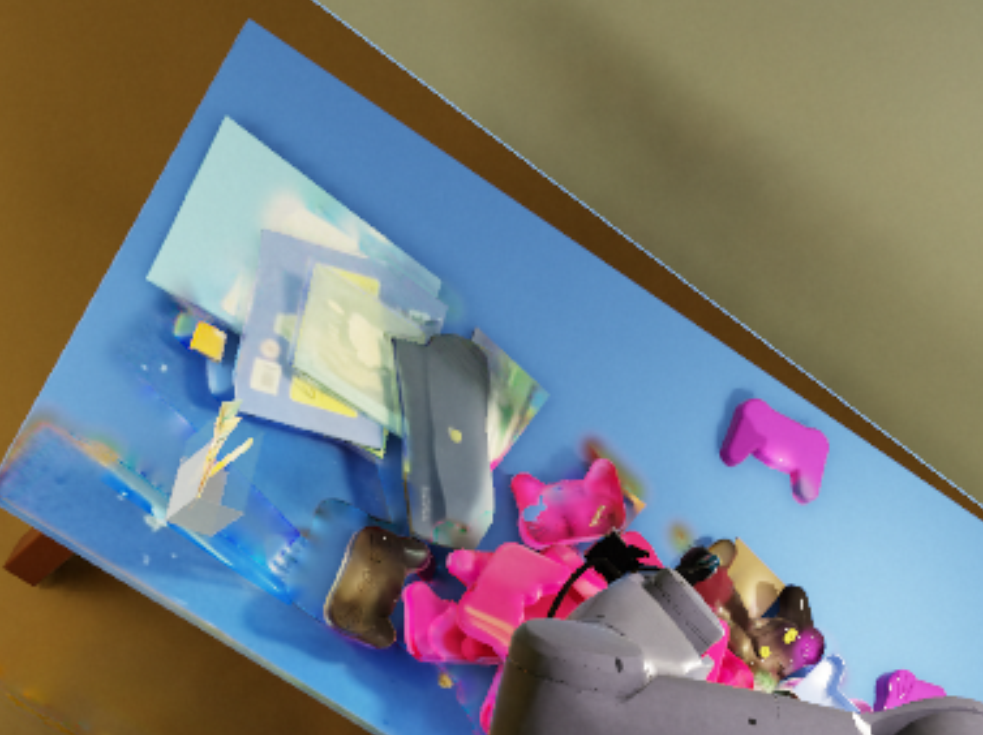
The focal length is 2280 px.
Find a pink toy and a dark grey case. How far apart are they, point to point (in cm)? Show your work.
Pink toy: pixel (520, 585), depth ≈ 230.3 cm
Dark grey case: pixel (434, 392), depth ≈ 235.2 cm
Difference across the image ≈ 21.5 cm
Depth difference = 235.2 - 230.3 = 4.9 cm
Total distance = √(difference across the image² + depth difference²) = √(21.5² + 4.9²) = 22.1 cm
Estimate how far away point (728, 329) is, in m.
3.146
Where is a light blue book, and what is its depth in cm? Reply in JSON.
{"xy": [246, 183], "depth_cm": 235.2}
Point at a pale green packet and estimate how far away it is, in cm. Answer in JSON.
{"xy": [366, 371], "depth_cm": 234.1}
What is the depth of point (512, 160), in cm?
307.3
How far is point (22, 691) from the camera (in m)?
2.630
